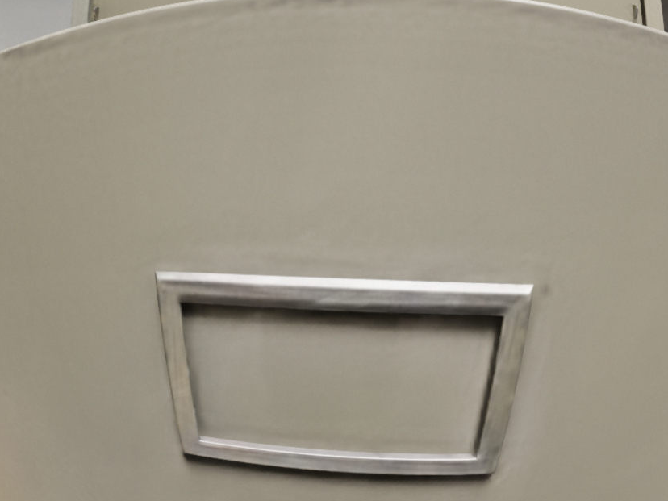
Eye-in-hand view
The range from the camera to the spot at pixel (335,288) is 92 millimetres.
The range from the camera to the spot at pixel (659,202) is 82 millimetres.
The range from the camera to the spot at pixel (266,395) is 102 millimetres.
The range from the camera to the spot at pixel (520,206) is 86 millimetres.
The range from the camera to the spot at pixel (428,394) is 98 millimetres.
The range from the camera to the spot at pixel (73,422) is 112 millimetres.
